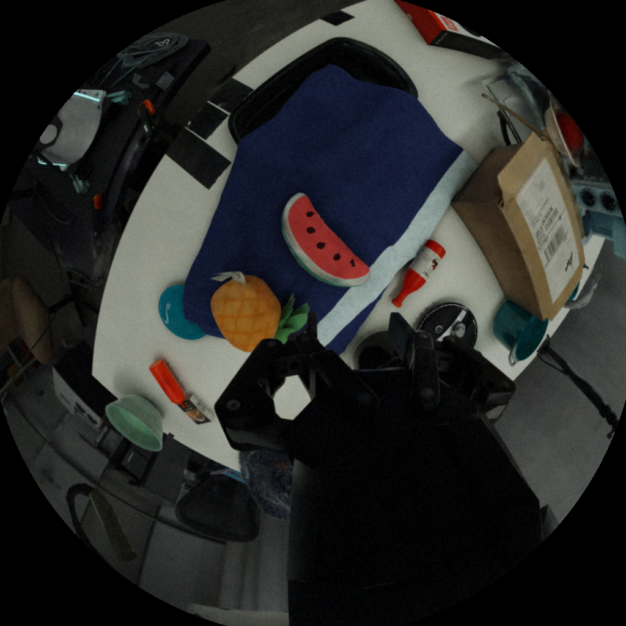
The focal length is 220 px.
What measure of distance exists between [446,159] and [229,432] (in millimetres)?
383

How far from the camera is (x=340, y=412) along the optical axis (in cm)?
7.7

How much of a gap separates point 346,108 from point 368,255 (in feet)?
0.663

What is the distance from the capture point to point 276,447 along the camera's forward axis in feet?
0.248

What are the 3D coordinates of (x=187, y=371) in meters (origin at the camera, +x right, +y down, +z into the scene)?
(-0.245, 0.114, 0.379)

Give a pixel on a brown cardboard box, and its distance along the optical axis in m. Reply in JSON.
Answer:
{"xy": [529, 211], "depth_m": 0.160}

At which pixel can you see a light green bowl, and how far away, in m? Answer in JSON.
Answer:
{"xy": [121, 411], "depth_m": 0.384}

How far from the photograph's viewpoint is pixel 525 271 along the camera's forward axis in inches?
8.07

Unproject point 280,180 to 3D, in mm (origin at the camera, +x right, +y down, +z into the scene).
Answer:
(-37, -152, 224)

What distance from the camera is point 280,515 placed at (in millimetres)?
439

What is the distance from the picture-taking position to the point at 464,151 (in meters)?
0.219

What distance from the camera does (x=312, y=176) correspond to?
0.716 ft

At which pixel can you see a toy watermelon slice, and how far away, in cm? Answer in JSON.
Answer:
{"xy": [325, 265], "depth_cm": 24.7}

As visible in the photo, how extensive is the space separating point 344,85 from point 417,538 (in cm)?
36.3

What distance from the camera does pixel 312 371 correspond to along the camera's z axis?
0.343 ft

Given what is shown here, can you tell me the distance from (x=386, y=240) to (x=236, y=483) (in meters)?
1.536

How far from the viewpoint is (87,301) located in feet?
3.577

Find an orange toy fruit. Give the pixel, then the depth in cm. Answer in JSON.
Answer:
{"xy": [254, 307], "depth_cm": 23.9}

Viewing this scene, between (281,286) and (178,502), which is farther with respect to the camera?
(178,502)

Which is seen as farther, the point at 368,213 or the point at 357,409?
the point at 368,213

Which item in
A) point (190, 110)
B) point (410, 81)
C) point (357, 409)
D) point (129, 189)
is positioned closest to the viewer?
point (357, 409)
